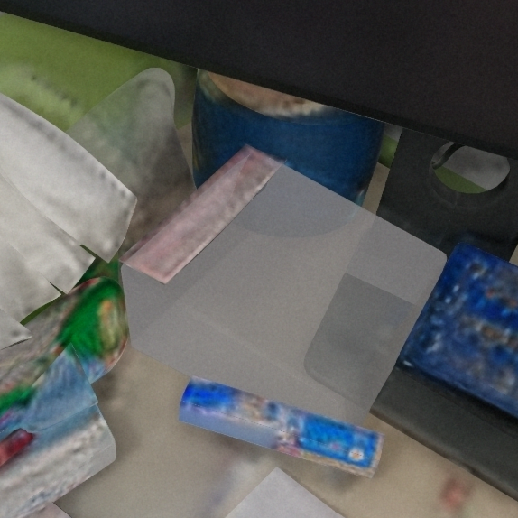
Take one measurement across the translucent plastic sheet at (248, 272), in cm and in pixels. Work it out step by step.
Physical span ≈ 15.5 cm
Edges: (155, 225), (400, 351)
Span in the image = √((400 - 155)² + (351 - 225)²) = 276 px
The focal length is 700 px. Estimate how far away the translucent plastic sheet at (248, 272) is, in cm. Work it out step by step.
Depth = focal length × physical span / span in the image = 700 × 15.5 / 276 = 39.3 cm
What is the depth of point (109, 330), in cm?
39.0
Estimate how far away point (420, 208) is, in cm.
46.0
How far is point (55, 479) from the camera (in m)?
0.336
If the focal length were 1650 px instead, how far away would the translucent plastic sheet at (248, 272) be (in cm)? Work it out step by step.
Depth = focal length × physical span / span in the image = 1650 × 15.5 / 276 = 92.7 cm
